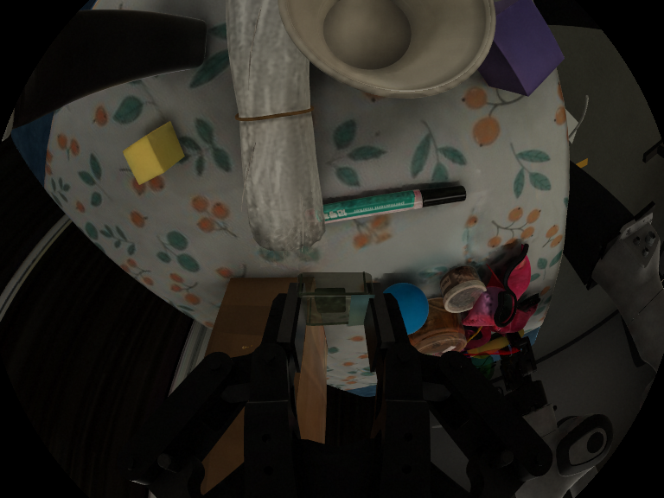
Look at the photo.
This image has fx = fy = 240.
### Estimate the real-world distance between the yellow cube at (139, 155) and the small translucent block at (316, 290). In mm, please. Just the number.
176

### Estimate depth: the small translucent block at (316, 290). In mm, please. Just the number.
99

### Estimate depth: the spot at (482, 131). In mm, please. Just the number.
157

### What's the camera's distance to the spot at (96, 204)? In mm, please. Just the number.
202

### Estimate the real-world distance between the spot at (223, 309) and the spot at (354, 84). In mm, please. Just the number.
261

### Measure how far the spot at (362, 152) and the spot at (458, 416) are from each other. In mm, please. Just the number.
182

### What's the range from the camera to the yellow cube at (139, 155)? In mm, please. Just the number.
136

### is the spot at (354, 84) nearer to camera compared to the spot at (223, 309)
Return a boolean.
true

